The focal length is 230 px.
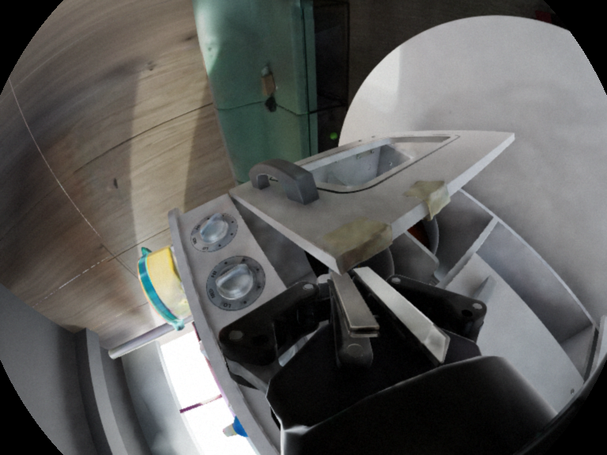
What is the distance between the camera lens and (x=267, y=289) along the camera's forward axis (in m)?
0.196

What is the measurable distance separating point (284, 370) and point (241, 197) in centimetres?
18.9

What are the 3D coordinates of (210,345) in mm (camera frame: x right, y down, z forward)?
(-75, 96, 157)

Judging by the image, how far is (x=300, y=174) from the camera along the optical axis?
0.141 metres

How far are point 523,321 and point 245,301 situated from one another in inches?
11.01

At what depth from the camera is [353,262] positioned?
0.087m

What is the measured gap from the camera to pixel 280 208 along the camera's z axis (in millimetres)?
154

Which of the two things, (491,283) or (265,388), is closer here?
(265,388)

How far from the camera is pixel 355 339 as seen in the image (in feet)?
0.229

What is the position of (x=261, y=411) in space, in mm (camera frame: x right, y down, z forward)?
(-31, 133, 126)

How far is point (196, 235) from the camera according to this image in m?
0.244

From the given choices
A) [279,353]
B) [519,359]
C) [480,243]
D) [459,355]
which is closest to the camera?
[459,355]

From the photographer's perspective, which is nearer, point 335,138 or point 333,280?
point 333,280

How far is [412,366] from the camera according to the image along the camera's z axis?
0.200 feet

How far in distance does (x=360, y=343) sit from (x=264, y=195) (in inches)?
6.25

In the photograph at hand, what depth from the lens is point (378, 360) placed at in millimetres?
66

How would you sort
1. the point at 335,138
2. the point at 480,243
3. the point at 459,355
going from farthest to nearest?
the point at 335,138 → the point at 480,243 → the point at 459,355

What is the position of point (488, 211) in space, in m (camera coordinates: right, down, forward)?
(0.267, -0.023, 0.254)

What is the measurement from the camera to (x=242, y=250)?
227mm

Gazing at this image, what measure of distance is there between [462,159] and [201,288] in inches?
9.90

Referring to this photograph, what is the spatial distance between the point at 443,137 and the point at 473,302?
0.227 metres

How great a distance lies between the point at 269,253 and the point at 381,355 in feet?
1.164
